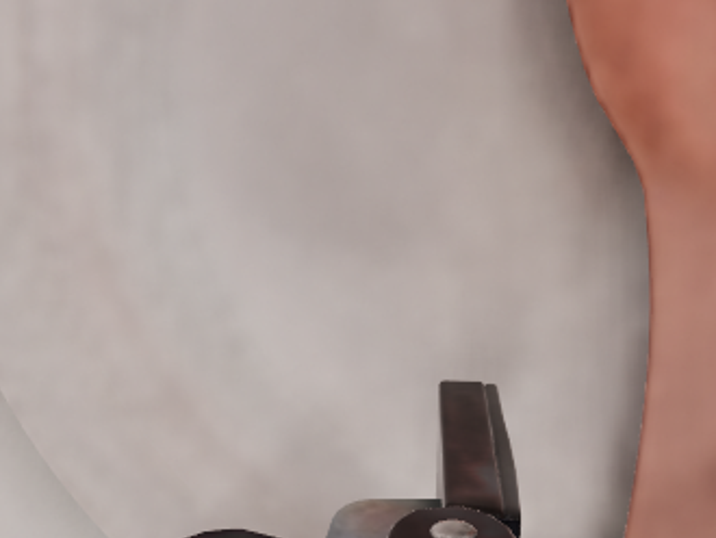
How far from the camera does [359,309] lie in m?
0.19

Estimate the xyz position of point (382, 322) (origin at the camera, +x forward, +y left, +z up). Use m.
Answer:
(0.191, -0.003, -0.007)

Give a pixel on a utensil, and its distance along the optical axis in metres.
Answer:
[712,3], 0.166 metres

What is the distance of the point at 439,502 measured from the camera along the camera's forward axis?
14.4 cm

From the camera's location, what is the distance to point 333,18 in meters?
0.18

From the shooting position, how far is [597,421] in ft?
0.62

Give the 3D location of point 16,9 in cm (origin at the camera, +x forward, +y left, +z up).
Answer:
(17.0, 4.2, 3.2)

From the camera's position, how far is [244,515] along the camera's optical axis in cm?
19.1

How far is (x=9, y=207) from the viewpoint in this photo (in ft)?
0.58

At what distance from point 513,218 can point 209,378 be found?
0.05 m

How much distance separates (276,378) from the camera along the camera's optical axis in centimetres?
19.6

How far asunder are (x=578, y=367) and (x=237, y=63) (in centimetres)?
6.1

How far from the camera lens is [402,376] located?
193mm
